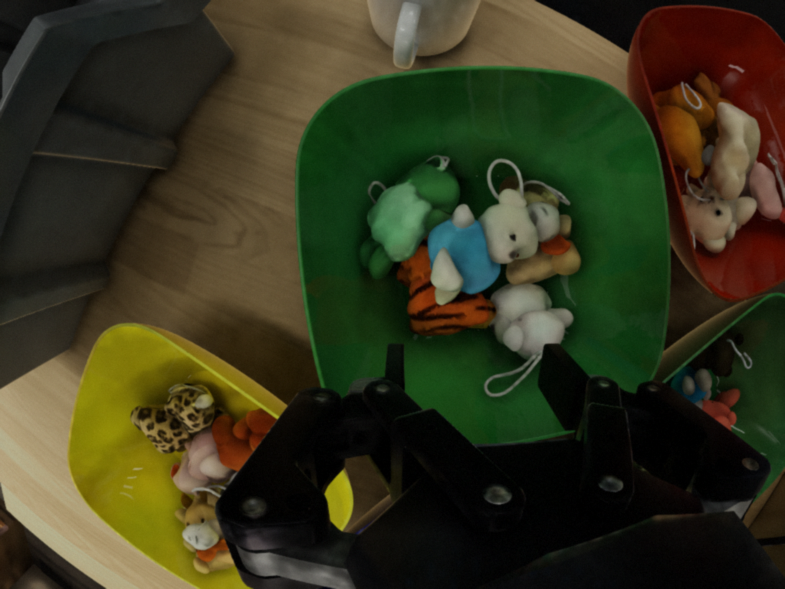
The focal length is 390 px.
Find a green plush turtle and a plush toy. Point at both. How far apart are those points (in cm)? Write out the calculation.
Green plush turtle: pixel (392, 239), depth ≈ 21.8 cm
Plush toy: pixel (508, 225), depth ≈ 20.6 cm
Offset in the image plane ≈ 6.4 cm
Depth offset = 21.8 - 20.6 = 1.2 cm
Total distance = √(offset in the image plane² + depth offset²) = √(6.4² + 1.2²) = 6.5 cm
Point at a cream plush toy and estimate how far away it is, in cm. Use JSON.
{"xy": [734, 170], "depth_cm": 18.4}
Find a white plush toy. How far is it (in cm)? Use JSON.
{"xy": [529, 333], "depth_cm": 22.5}
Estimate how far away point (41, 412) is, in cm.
29.7
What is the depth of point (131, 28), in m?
0.124
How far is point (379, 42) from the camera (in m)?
0.243
